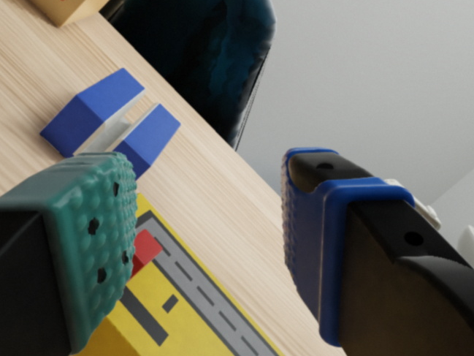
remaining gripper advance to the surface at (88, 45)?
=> Roughly 32.7 centimetres.
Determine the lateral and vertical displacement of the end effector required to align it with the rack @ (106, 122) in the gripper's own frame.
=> Left: 6.1 centimetres, down: 7.8 centimetres.
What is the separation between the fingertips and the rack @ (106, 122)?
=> Roughly 19.6 centimetres.
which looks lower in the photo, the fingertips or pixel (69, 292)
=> Pixel (69, 292).
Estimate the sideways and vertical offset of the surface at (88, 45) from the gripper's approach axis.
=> Left: 10.6 centimetres, down: 9.7 centimetres.
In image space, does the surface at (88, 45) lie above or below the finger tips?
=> Above.
